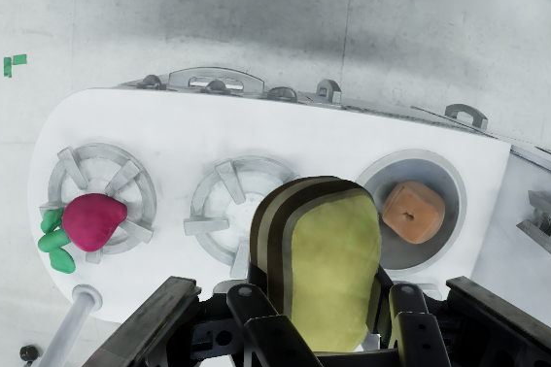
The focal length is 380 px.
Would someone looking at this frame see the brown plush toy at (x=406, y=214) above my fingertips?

yes

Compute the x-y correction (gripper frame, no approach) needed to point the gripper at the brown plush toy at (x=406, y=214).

159 millimeters right and 63 millimeters down

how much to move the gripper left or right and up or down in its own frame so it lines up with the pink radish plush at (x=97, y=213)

181 millimeters left and 36 millimeters down

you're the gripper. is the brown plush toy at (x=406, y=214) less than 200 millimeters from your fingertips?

no

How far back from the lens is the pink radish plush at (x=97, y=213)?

~359 millimeters

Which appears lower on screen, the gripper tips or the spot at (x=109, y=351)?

the spot at (x=109, y=351)

